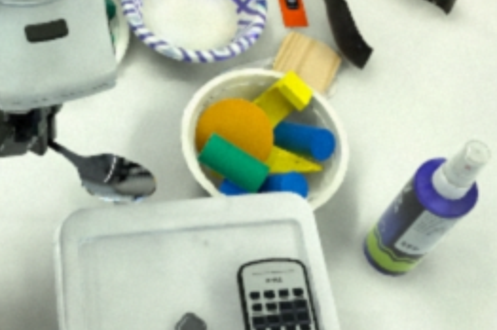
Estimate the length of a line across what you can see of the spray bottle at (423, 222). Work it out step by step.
Physical span: about 5.1 cm
Edges: (396, 196), (441, 240)
Apparent span = sqrt((441 - 396)^2 + (240 - 196)^2) = 63 px
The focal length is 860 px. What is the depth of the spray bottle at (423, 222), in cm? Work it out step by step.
Depth = focal length * physical span / apparent span = 860 * 5.1 / 63 = 69.6 cm
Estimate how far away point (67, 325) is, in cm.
60.2
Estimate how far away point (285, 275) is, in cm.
61.2
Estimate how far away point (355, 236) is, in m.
0.799
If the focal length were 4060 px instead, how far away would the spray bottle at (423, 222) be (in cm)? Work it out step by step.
Depth = focal length * physical span / apparent span = 4060 * 5.1 / 63 = 328.7 cm
